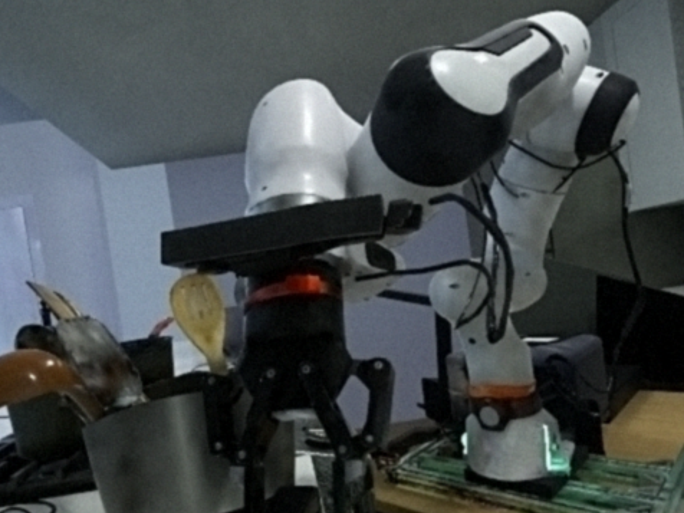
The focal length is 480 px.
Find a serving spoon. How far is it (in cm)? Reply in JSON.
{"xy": [98, 344], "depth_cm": 43.3}
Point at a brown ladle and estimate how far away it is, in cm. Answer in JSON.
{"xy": [36, 365], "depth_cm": 36.9}
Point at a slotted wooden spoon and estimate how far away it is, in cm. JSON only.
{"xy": [214, 325], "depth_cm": 57.9}
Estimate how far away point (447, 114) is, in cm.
31.9
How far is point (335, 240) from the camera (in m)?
0.282
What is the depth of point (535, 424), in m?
0.837
